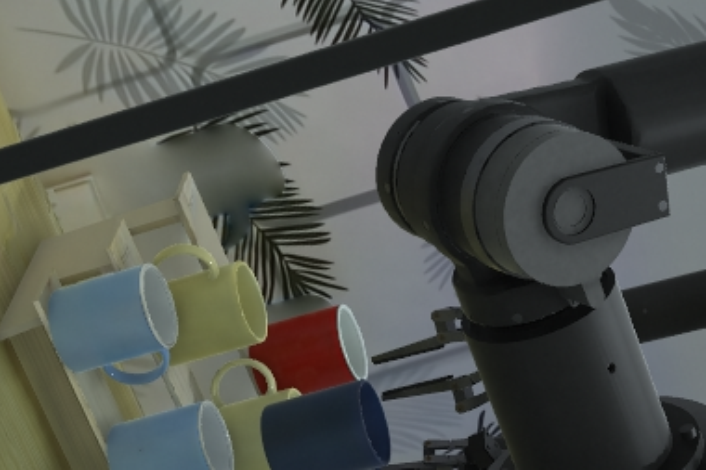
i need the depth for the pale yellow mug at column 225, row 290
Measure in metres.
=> 2.12 m
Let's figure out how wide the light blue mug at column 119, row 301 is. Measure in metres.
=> 0.12 m
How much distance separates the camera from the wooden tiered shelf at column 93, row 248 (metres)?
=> 2.18 m
